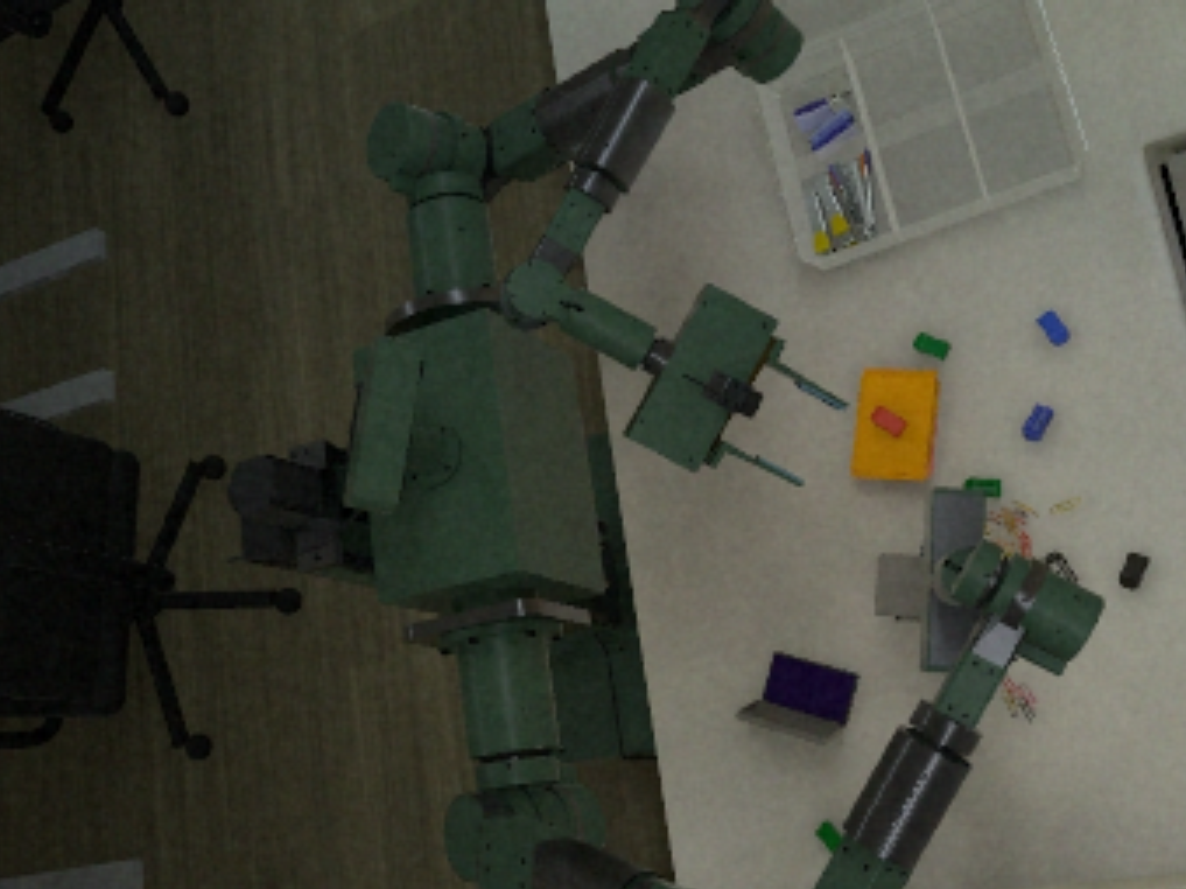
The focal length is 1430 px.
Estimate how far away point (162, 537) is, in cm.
288.4
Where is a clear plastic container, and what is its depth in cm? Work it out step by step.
Pixel: (932, 106)
Opposite edges: (773, 166), (1059, 64)
Apparent size = √((1059 − 773)² + (166 − 64)²) = 304 px
Actual size ≈ 30.2 cm
Depth = focal length × actual size / apparent size = 1430 × 30.2 / 304 = 142.1 cm
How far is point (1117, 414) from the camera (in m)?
1.402
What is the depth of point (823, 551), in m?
1.516
